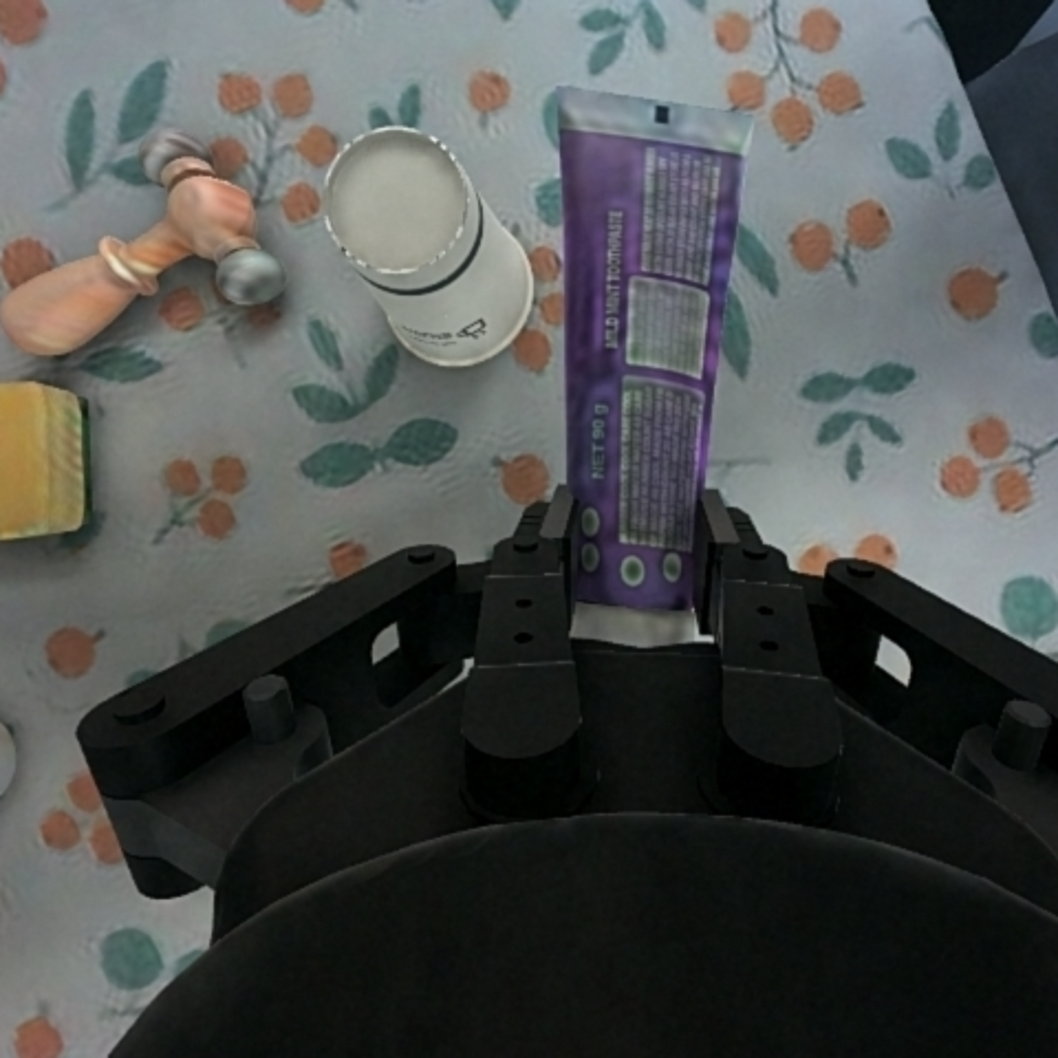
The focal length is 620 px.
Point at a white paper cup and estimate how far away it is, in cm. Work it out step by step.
Pixel: (446, 265)
Edge pixels: (357, 138), (499, 352)
Span in the image = √((499 − 357)² + (352 − 138)²) = 257 px
True span ≈ 10.3 cm
Depth = focal length × true span ÷ span in the image = 620 × 10.3 ÷ 257 = 24.8 cm
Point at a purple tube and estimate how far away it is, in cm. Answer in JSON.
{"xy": [624, 353], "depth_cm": 14.4}
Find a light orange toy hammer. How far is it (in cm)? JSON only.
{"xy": [47, 325], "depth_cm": 28.1}
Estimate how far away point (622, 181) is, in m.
0.158
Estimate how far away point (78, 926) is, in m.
0.311
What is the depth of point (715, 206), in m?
0.159
